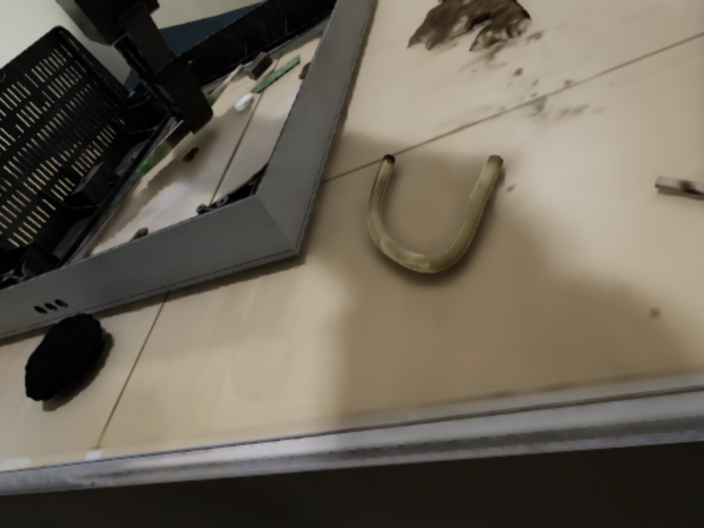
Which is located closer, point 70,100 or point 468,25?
point 468,25

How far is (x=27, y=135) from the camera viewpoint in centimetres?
46.8

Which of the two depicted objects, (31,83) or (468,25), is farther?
(31,83)

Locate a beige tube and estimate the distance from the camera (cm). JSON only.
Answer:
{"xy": [457, 250], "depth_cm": 19.3}

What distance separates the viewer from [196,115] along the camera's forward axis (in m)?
0.449

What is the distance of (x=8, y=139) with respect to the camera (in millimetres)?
451

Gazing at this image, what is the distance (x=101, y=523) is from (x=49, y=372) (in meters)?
0.322

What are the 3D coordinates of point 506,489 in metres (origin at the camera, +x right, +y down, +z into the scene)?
(0.090, 0.131, 0.285)

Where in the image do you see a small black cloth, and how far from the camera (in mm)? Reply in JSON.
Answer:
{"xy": [71, 354], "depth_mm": 273}

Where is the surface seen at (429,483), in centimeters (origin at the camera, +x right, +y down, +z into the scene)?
(4.7, 13.3, 29.4)

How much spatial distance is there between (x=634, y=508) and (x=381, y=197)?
0.231m

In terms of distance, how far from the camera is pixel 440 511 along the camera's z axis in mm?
329

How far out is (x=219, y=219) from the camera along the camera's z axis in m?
0.241

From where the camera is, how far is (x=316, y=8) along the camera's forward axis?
1.757ft

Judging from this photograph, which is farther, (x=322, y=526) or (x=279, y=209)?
(x=322, y=526)

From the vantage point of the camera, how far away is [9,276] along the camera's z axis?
37.6 cm

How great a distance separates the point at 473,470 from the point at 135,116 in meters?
0.549

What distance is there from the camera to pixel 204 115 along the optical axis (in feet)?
1.499

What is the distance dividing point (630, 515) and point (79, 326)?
1.138ft
